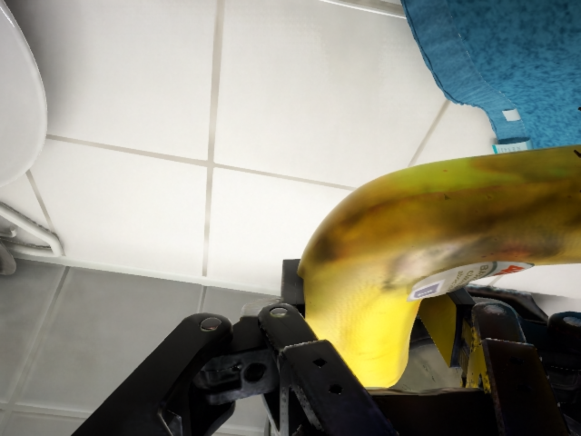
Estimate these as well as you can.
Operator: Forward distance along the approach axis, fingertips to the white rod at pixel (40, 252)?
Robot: 17.0cm
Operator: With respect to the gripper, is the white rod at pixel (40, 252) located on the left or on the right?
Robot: left
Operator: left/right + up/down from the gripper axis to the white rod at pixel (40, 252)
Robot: left 21.5cm; down 5.5cm
